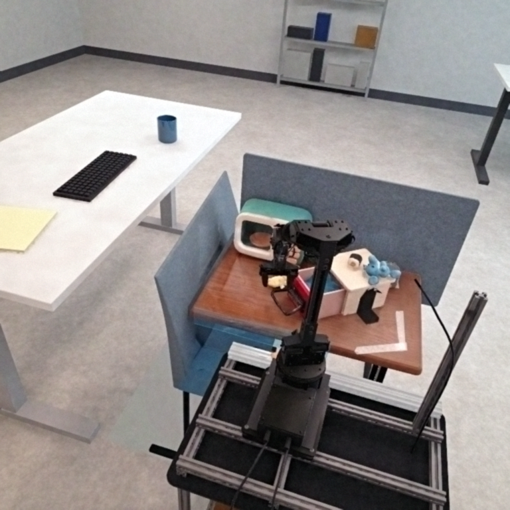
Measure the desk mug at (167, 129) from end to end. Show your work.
True size: about 12.2 cm
Endpoints: (167, 115), (167, 143)
Size in pixels = 143 - 115 = 28 px
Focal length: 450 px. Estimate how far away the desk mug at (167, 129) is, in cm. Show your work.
Distance = focal length * true size / size in pixels = 450 * 12.2 / 28 = 196.1 cm
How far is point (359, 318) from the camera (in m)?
1.201
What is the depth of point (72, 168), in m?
1.638
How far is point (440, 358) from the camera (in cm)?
198.8
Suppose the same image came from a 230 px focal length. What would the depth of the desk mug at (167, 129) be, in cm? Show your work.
Distance = focal length * true size / size in pixels = 230 * 12.2 / 28 = 100.2 cm
